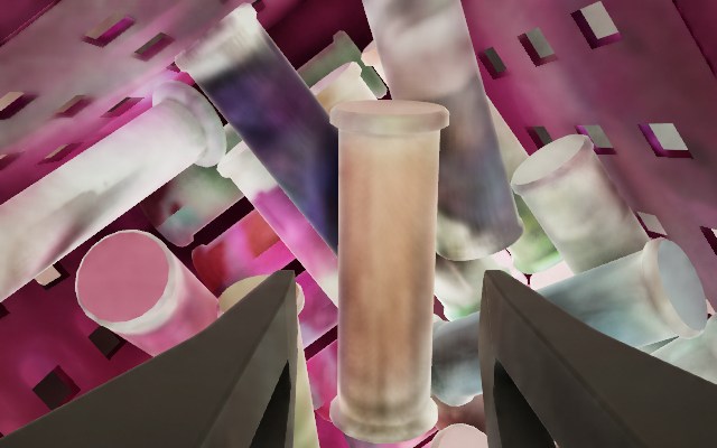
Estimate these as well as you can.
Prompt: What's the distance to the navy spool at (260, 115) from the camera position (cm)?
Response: 14

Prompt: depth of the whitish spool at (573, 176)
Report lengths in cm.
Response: 14

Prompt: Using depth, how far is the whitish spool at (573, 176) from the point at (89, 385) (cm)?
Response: 10

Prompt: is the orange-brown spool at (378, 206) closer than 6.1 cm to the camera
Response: No.

